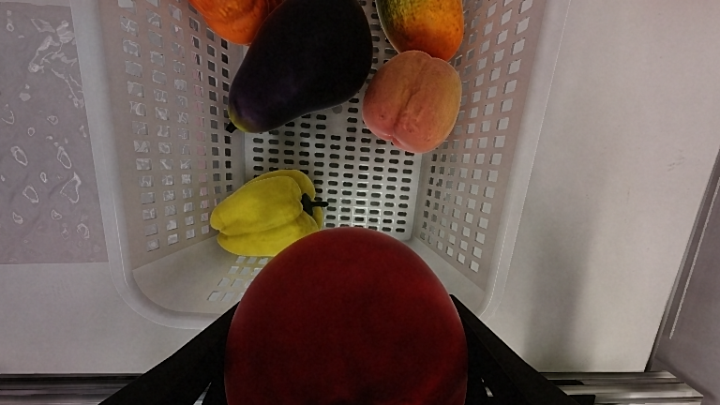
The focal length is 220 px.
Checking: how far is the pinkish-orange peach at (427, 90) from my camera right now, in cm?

14.6 centimeters

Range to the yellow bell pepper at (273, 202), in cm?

16.4 centimeters

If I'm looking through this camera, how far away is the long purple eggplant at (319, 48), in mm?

142 millimeters

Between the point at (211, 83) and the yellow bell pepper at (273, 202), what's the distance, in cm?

15.4 centimeters

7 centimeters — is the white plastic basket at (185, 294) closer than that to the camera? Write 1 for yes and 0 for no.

0

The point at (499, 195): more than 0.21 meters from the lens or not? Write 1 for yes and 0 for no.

0

